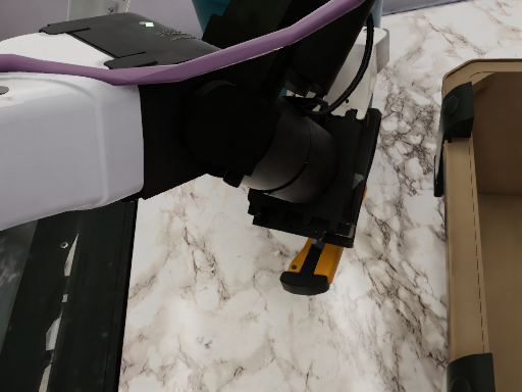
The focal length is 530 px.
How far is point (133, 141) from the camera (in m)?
0.200
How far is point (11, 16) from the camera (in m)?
0.950
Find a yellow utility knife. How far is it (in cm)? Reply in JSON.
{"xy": [317, 265], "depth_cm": 42.7}
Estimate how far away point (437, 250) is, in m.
0.593
